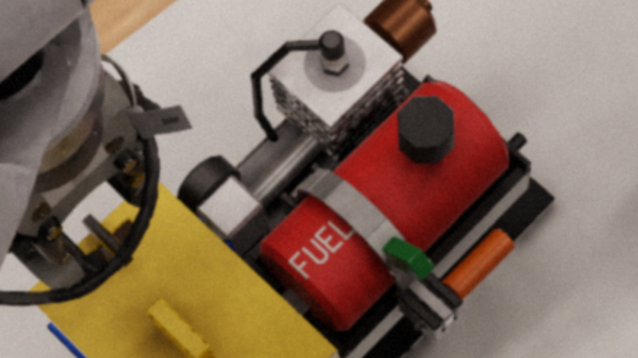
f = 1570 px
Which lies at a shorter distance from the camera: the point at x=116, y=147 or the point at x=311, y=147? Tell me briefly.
Looks like the point at x=116, y=147.
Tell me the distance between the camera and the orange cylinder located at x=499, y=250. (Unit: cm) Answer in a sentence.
The depth is 82.0 cm.
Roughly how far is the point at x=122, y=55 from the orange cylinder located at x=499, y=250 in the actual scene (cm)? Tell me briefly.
About 30.9 cm.
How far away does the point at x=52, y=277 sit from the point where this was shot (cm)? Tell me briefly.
Roughly 71.1 cm from the viewpoint.
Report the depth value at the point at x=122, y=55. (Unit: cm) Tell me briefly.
Estimated at 100.3 cm.
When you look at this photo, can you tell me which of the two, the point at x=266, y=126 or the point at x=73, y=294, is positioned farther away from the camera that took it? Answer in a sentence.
I'd go with the point at x=266, y=126.
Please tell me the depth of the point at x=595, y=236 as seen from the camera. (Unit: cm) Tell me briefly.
93.9 cm.
